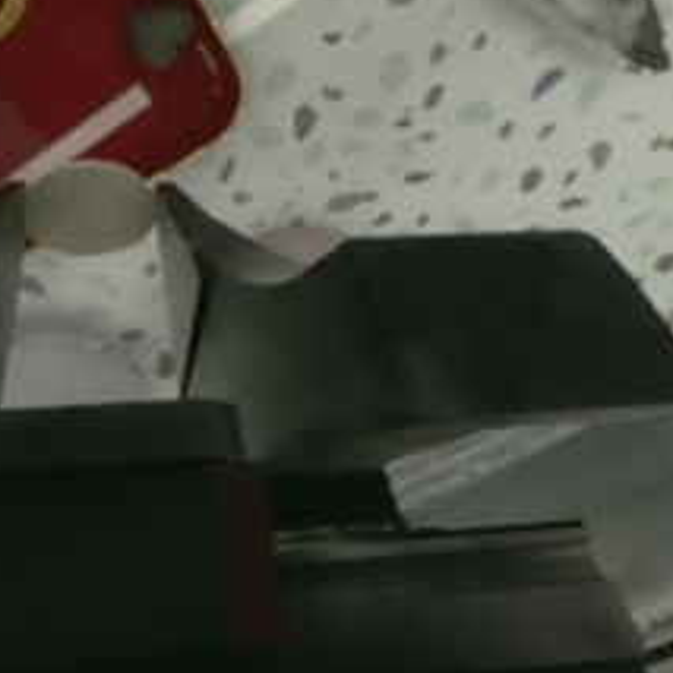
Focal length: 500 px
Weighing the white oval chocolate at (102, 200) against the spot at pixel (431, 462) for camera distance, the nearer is the white oval chocolate at (102, 200).
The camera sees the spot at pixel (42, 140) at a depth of 0.192 m.
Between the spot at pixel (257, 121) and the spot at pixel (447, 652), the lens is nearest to the spot at pixel (447, 652).
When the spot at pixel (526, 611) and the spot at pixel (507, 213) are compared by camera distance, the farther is the spot at pixel (507, 213).
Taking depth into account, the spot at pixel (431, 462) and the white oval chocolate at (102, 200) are 0.425 m apart.
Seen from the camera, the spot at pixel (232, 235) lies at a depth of 0.096 m.
